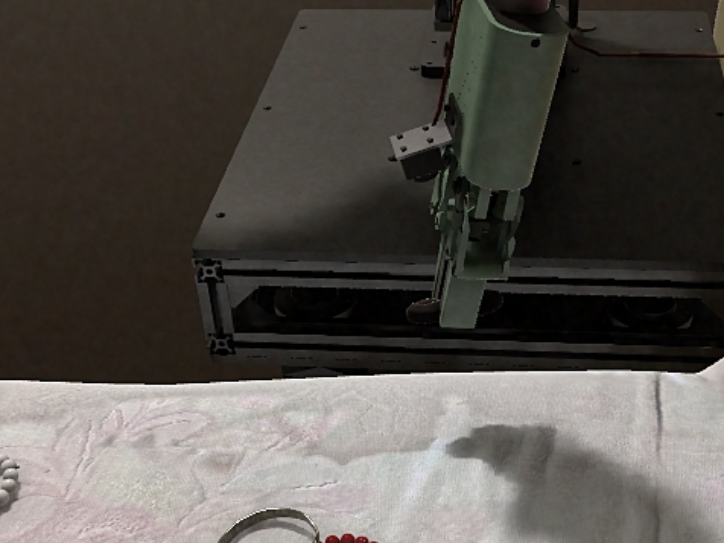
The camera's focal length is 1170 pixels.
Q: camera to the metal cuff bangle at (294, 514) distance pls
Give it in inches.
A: Maybe 27.7 in.
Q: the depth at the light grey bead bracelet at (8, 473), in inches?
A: Close to 29.9 in.
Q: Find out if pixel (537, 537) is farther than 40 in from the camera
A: No.
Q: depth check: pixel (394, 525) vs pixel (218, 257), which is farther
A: That would be pixel (218, 257).
